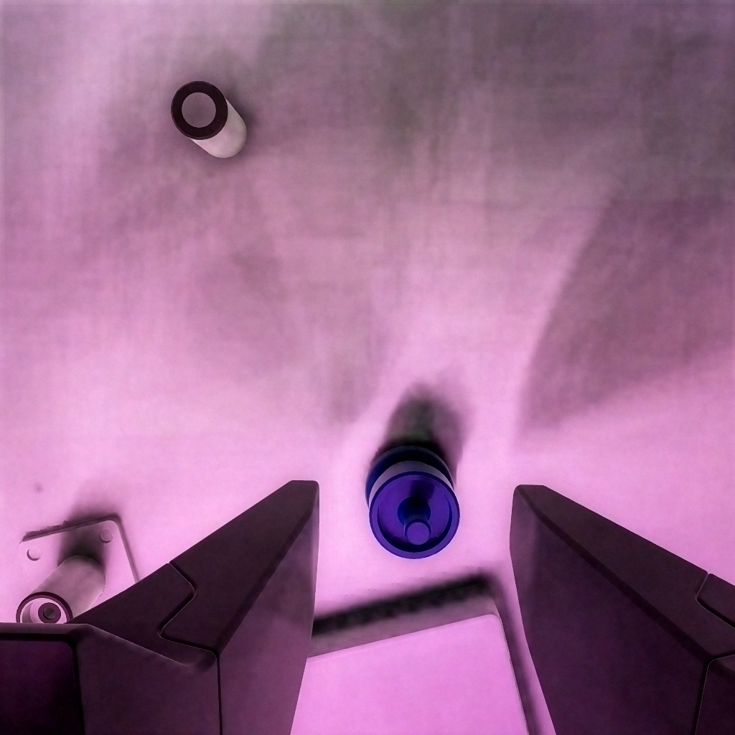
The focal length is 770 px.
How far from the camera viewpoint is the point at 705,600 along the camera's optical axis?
0.069 metres

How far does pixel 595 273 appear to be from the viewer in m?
0.124

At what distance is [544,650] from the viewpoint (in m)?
0.093

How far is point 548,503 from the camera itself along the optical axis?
0.098m

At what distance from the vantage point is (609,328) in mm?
125

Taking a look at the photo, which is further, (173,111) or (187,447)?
(187,447)

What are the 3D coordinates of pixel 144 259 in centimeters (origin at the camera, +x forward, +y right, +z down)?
(12.3, -3.6, -1.7)

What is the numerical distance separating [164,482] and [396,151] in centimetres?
6.6

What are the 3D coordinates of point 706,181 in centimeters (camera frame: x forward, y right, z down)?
(12.2, 5.4, -3.0)

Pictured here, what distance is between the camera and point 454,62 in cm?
12.0

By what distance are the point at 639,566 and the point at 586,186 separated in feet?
0.219

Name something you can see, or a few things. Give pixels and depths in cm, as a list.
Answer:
- blue stepped cylinder (410,498): 11.4 cm

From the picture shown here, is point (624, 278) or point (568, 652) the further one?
point (624, 278)

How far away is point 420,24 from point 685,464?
0.272 feet

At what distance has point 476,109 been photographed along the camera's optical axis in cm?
12.0

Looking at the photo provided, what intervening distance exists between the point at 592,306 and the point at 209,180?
6.5cm

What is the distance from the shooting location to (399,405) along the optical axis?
4.98 inches
